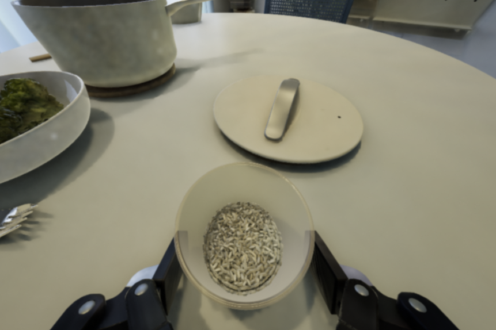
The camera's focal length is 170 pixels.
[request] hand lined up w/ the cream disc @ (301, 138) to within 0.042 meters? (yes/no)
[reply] no
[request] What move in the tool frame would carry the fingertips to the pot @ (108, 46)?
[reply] 0.181 meters left, 0.180 meters up and 0.131 meters forward
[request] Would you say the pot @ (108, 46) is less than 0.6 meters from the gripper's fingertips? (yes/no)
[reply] yes
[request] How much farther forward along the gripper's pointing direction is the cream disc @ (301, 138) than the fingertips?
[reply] 0.073 meters
